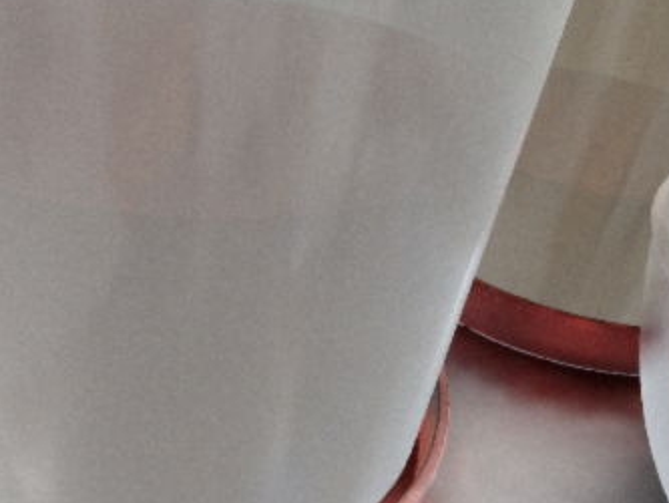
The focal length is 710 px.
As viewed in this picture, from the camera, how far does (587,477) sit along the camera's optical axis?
18.3cm

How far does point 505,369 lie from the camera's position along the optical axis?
0.21 meters

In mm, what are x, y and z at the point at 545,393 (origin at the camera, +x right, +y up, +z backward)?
(59, -40, -208)

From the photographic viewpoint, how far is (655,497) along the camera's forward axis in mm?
181

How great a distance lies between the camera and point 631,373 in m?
0.22

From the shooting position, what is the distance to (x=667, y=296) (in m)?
0.14

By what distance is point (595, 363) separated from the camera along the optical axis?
21.6 cm

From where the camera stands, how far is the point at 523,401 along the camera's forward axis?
0.669 feet

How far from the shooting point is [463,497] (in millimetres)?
171

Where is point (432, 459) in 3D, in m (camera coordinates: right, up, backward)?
(0.021, -0.044, -0.154)
